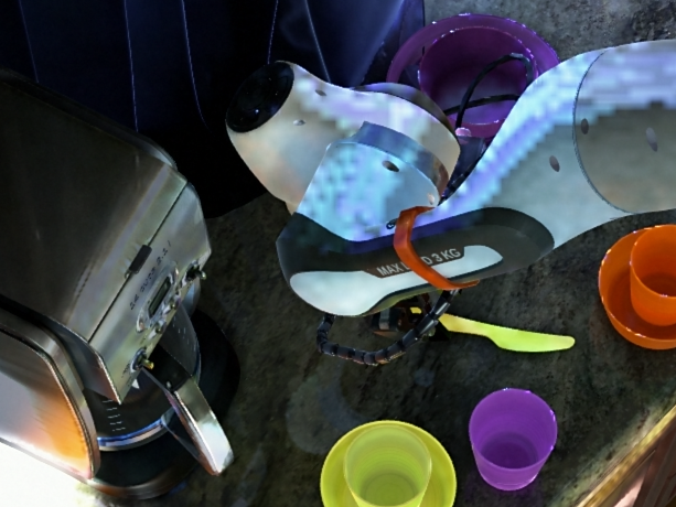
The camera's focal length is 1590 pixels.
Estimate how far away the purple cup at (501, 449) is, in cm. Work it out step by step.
True size ≈ 9.4 cm
Edges: (486, 481), (531, 392)
Apparent size = √((531 - 486)² + (481 - 392)²) = 100 px
Distance from the camera = focal length · true size / apparent size = 1590 · 9.4 / 100 = 149.5 cm
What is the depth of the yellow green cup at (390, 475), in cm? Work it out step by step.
True size ≈ 7.6 cm
Edges: (344, 460), (426, 487)
Apparent size = √((426 - 344)² + (487 - 460)²) = 86 px
Distance from the camera = focal length · true size / apparent size = 1590 · 7.6 / 86 = 140.5 cm
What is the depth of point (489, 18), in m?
1.661
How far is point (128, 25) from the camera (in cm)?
145.8
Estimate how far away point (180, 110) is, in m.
1.562
